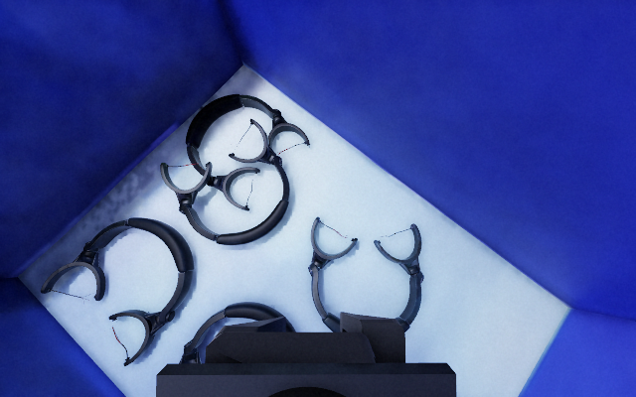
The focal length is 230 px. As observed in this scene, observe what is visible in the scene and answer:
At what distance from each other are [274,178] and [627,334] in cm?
48.6

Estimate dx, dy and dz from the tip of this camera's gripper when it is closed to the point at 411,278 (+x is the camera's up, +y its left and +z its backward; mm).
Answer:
(-21, -142, -163)

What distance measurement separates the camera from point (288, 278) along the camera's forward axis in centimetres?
35.0

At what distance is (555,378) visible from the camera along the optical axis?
0.298 m

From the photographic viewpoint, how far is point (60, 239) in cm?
36.0

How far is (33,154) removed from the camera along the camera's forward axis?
27.1 cm

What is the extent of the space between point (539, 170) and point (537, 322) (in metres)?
0.281

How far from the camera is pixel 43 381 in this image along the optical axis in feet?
0.876

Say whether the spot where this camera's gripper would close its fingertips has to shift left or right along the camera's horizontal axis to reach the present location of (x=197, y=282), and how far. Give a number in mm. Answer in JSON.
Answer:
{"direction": "left", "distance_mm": 177}

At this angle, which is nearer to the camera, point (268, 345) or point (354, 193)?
point (268, 345)

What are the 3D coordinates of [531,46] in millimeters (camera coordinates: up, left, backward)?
(92, -128, -140)

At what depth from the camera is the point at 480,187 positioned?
26.0cm

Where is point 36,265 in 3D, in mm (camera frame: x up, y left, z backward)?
(-101, 426, -351)

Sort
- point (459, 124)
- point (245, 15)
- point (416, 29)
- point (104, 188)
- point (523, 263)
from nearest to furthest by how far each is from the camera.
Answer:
point (416, 29)
point (459, 124)
point (245, 15)
point (523, 263)
point (104, 188)

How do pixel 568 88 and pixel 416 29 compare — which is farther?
pixel 416 29

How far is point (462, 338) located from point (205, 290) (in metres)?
0.381

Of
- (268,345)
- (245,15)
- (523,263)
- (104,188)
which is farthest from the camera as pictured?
(104,188)

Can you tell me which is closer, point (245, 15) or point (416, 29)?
point (416, 29)

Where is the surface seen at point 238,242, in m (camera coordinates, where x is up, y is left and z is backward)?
(-0.063, 0.113, -0.332)

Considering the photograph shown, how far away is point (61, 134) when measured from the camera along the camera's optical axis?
27.8cm

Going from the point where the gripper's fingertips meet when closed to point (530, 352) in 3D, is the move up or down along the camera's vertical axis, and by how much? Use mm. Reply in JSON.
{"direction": "down", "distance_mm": 123}

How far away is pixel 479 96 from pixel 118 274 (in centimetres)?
49.8

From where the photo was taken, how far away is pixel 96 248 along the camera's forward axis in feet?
1.129

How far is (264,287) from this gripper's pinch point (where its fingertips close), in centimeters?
18.8

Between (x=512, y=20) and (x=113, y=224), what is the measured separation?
1.582 ft

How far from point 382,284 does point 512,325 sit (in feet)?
0.636

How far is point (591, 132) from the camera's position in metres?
0.152
